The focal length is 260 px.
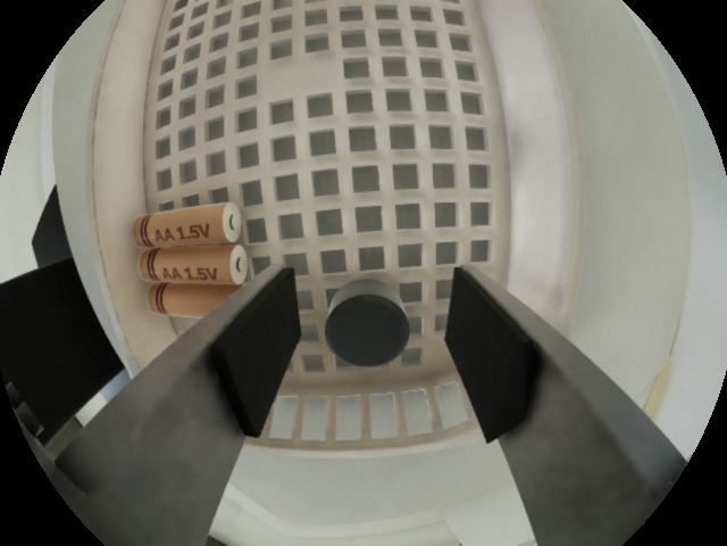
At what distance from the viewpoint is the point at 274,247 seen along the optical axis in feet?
0.30

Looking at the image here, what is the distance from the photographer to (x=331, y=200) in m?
0.09

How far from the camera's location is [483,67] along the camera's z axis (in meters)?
0.07

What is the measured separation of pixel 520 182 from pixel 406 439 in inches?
4.09

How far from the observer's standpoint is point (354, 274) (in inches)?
3.67

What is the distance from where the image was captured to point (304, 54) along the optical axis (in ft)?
0.23

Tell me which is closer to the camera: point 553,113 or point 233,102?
point 553,113

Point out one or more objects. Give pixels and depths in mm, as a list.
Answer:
- orange battery (214, 230): 75 mm
- white tray (535, 61): 51 mm
- black cylinder (357, 312): 78 mm

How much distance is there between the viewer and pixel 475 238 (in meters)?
0.09

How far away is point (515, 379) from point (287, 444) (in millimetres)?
88

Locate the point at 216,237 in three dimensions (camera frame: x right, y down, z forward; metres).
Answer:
(-0.049, -0.012, 0.076)

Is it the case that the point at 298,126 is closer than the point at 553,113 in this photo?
No

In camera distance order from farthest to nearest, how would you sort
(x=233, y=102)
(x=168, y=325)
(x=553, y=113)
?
(x=168, y=325) → (x=233, y=102) → (x=553, y=113)

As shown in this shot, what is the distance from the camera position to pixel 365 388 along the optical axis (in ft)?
0.34

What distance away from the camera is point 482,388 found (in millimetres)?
47

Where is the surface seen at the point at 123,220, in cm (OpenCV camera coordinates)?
(-9.5, -2.1, 7.0)

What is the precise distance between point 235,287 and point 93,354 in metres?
0.24

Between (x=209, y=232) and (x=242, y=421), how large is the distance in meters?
0.06
